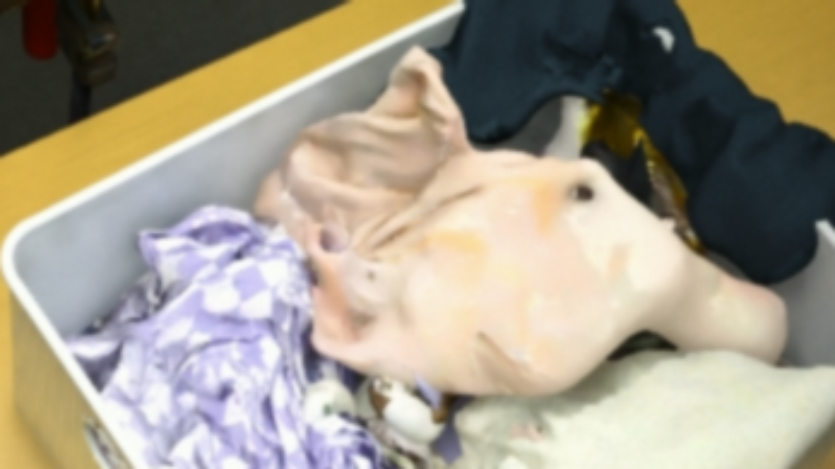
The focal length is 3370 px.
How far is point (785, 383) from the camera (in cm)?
168.1
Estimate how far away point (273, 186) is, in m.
1.79
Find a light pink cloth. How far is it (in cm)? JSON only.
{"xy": [504, 232], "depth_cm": 169.9}
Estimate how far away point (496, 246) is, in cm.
169.8
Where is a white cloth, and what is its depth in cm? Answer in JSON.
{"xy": [638, 424], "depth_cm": 167.5}
